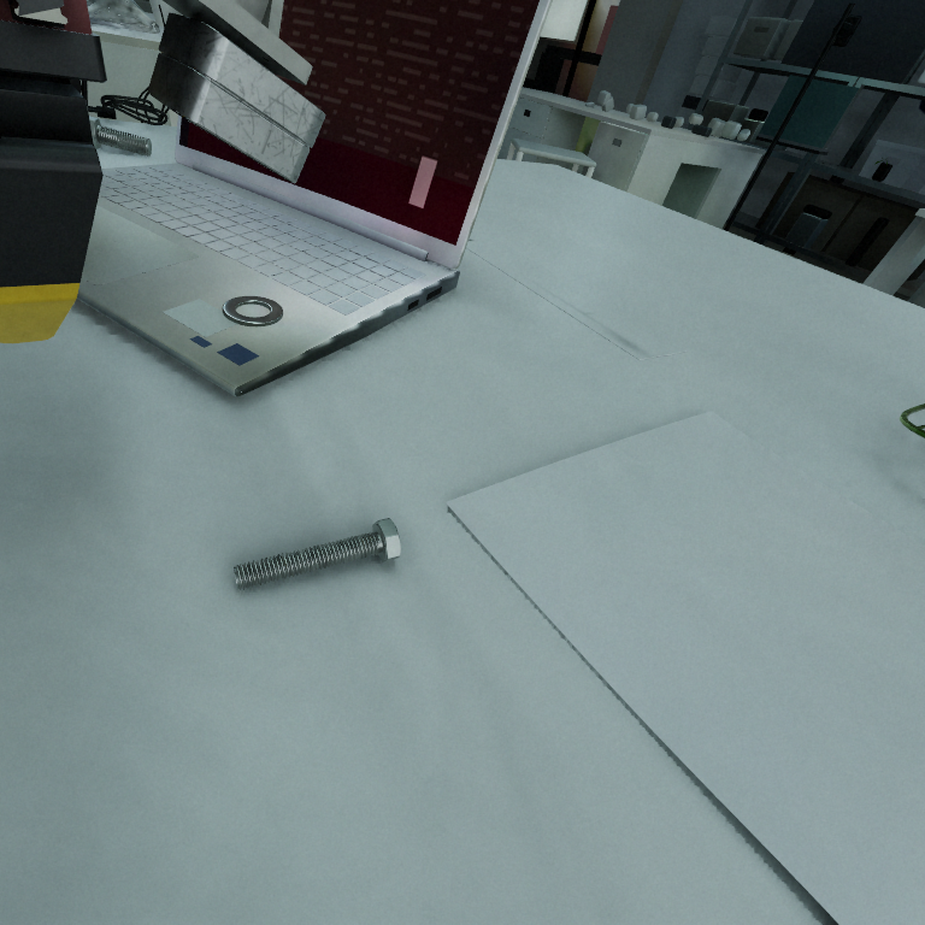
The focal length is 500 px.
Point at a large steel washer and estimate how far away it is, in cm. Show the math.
Position in the image: (258, 320)
Opposite edges: (223, 311), (283, 311)
Size in the image = 283 − 223 = 60 px
Real size ≈ 3.6 cm
Depth = focal length × real size ÷ size in the image = 500 × 3.6 ÷ 60 = 30.0 cm
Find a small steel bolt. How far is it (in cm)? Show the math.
Position in the image: (287, 566)
Opposite edges: (234, 577), (399, 536)
Size in the image = √((399 − 234)² + (577 − 536)²) = 170 px
Real size ≈ 6.1 cm
Depth = focal length × real size ÷ size in the image = 500 × 6.1 ÷ 170 = 17.9 cm
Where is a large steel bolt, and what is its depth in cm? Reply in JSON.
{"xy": [134, 142], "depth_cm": 59.0}
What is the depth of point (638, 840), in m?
0.142
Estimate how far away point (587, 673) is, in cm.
17.8
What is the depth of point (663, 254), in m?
0.669
